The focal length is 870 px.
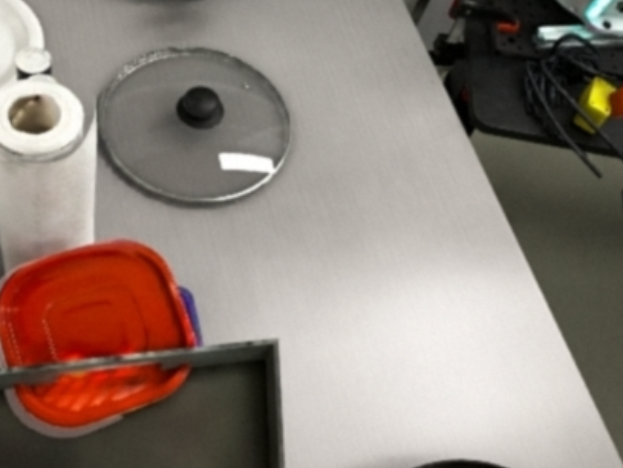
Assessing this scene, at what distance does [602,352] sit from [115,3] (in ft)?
5.022

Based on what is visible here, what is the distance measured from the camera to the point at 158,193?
1036 mm

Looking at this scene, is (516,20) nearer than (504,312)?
No

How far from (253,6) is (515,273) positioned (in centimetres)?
52.8

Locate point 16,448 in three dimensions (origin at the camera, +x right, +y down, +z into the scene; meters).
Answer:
(-0.235, 0.170, 0.705)

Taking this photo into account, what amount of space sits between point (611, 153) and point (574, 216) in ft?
3.876

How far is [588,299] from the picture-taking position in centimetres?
224.5

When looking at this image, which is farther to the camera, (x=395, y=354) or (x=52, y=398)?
(x=395, y=354)

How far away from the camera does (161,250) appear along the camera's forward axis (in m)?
1.012

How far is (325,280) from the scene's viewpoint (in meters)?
1.041

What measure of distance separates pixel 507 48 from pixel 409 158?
0.252 m

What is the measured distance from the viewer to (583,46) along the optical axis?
4.227 ft

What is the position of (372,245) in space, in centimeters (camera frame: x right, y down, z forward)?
(7.6, 1.3, 108.1)

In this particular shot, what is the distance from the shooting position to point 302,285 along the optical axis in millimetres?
1031

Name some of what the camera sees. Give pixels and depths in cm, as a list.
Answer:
- red lidded food container (45, 427): 71.3 cm
- white paper towel roll (40, 121): 78.2 cm

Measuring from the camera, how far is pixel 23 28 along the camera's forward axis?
43.59 inches

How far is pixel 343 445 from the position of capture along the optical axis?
0.948m

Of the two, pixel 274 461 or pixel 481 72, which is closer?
pixel 274 461
